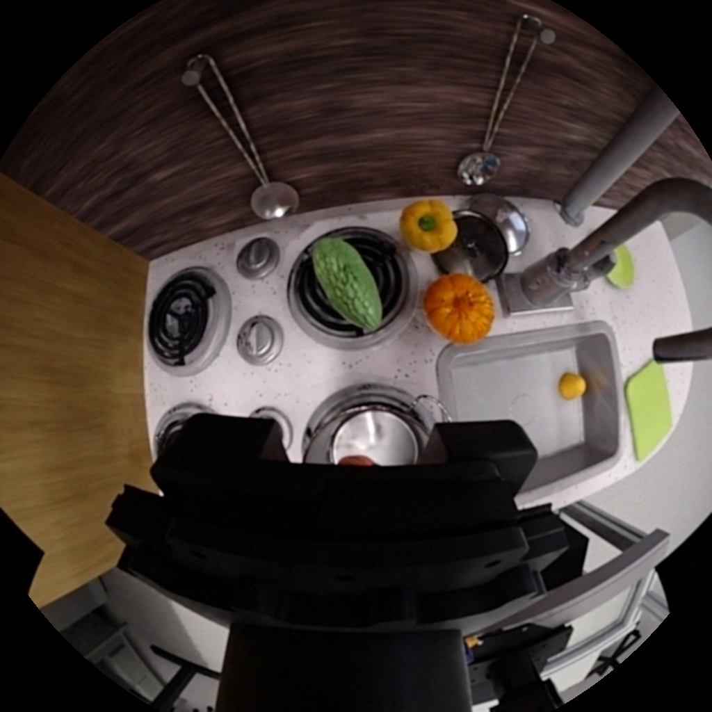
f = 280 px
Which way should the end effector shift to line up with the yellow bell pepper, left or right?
right

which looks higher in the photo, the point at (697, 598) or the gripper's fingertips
the gripper's fingertips

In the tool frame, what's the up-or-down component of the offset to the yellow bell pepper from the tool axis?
12.2 centimeters up

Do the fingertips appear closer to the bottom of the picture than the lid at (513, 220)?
yes

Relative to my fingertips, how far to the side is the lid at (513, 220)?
17.8 centimeters right

